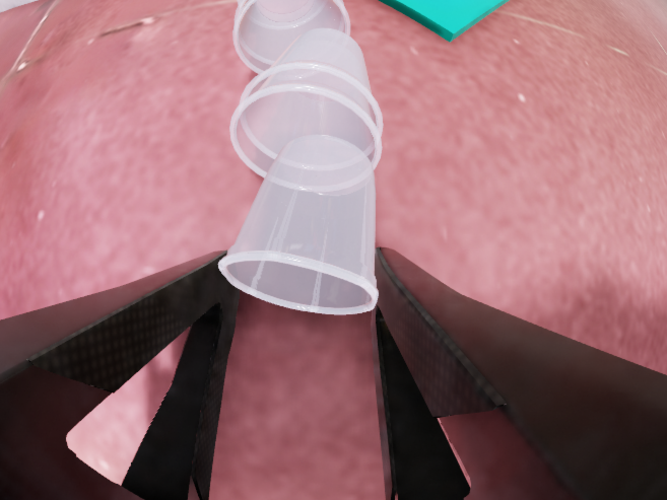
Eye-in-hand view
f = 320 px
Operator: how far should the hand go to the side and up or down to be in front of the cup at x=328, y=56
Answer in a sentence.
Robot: That's 0.006 m to the right and 0.051 m up.
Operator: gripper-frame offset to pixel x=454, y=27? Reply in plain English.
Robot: Roughly 0.065 m to the right, 0.071 m up and 0.088 m forward.
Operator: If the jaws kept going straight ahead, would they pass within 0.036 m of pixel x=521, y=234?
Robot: No.
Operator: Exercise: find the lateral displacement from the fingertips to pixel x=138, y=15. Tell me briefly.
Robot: 0.103 m to the left, roughly.
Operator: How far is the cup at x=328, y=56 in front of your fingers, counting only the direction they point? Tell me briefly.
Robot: 0.023 m.
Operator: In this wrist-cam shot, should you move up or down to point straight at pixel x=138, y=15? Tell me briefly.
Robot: Up, toward pixel x=138, y=15.
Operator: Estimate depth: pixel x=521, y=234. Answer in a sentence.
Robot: I'd say 0.102 m.
